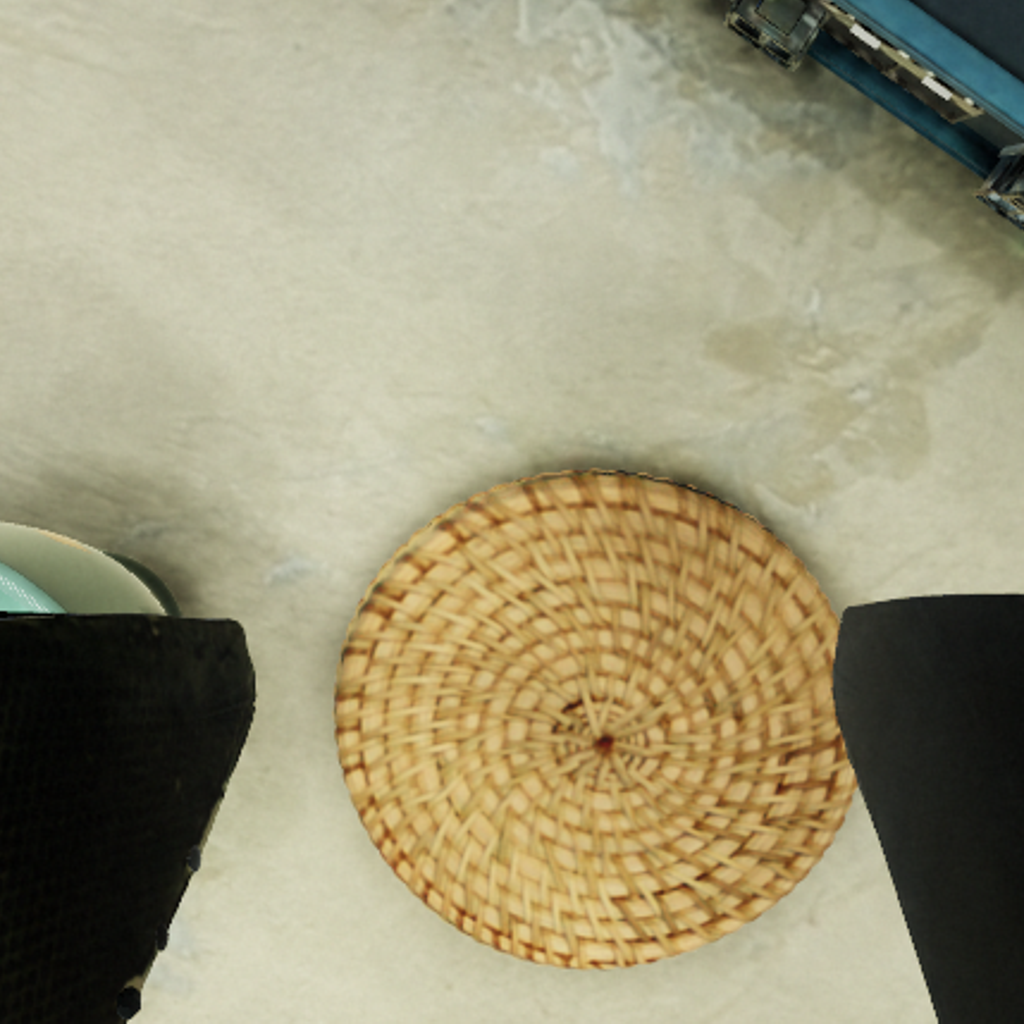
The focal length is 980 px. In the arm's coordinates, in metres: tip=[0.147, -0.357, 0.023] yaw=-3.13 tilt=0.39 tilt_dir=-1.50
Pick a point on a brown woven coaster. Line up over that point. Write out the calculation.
Brown woven coaster: at (552, 812)
Going straight down, the gripper lands at: (595, 437)
Error right in the picture ≈ -0.010 m
Error up in the picture ≈ -0.078 m
Picture right, in the arm's axes = (cos(yaw), sin(yaw)) = (cos(-3.13), sin(-3.13)) = (-1.000, -0.012)
Picture up, in the arm's axes = (-sin(yaw), cos(yaw)) = (0.012, -1.000)
Move = error right * picture right + error up * picture up = -0.010 * (-1.000, -0.012) + (-0.078) * (0.012, -1.000) = (0.009, 0.078) m
New position = tip + move = (0.147, -0.357) + (0.009, 0.078) = (0.156, -0.279) m
Length of the move = sqrt(0.009^2 + 0.078^2) = 0.079 m
Lined up already (within 0.02 m)? 0.079 >= 0.02, so no
